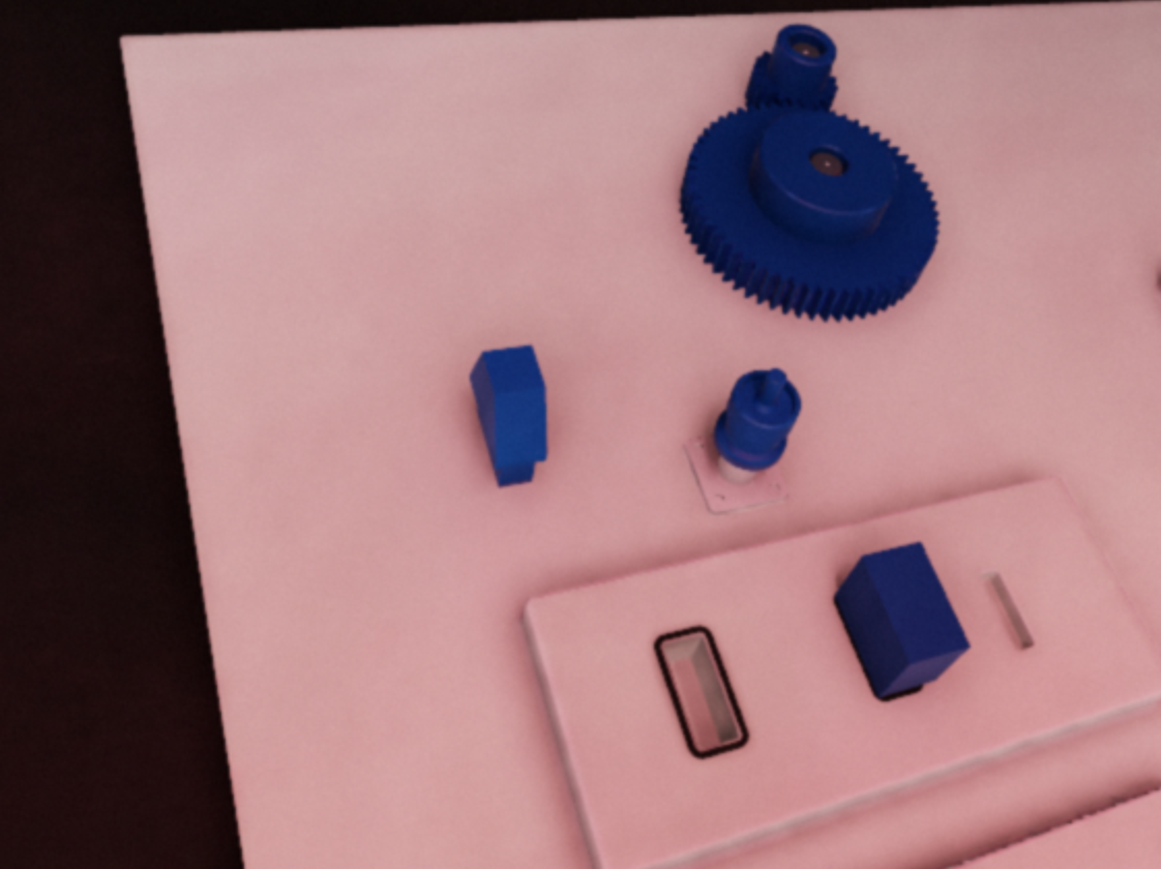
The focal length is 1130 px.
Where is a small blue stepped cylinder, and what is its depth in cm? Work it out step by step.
Location: (758, 435)
Endpoints: (726, 402), (788, 433)
Span in pixels = √((788 − 726)² + (433 − 402)²) = 69 px
Physical span ≈ 1.3 cm
Depth = focal length × physical span / span in pixels = 1130 × 1.3 / 69 = 21.3 cm
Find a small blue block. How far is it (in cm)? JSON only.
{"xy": [518, 443], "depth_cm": 20.6}
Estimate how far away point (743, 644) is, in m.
0.20
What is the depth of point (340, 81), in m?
0.27
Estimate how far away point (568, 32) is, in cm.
29.4
